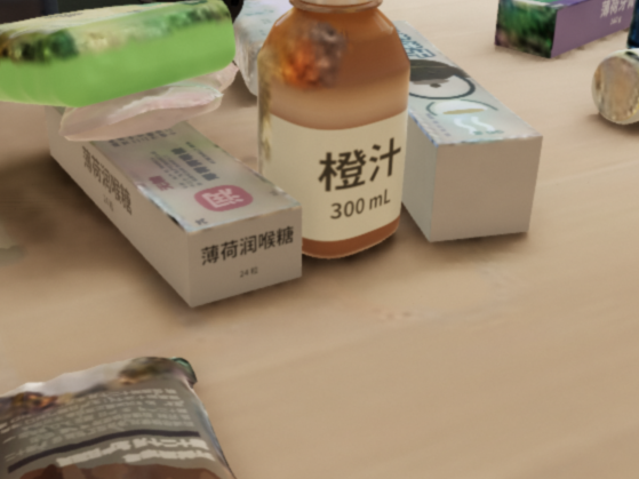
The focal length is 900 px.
> Guess how far the green tissue pack seen at column 189, row 37 is from the lens.
roughly 47.0 centimeters
> camera-to-surface at column 6, row 113 minus camera-to-surface at column 332, row 327?
roughly 22.9 centimeters
> please estimate depth for the amber bottle seen at column 359, row 151
roughly 43.0 centimeters
> How far into the scene is the surface at column 520, row 225, counting from the camera?
roughly 48.6 centimeters
> How far is it from the surface at column 359, row 6 over to the surface at column 332, row 327?
roughly 14.6 centimeters
> From where the camera is, is the surface at column 359, row 6 the more distant one compared to the surface at column 460, row 425? (yes/no)
yes
> depth of the surface at column 439, row 321
roughly 41.2 centimeters
> Guess how far the surface at column 392, row 469 is from the lens.
roughly 32.6 centimeters
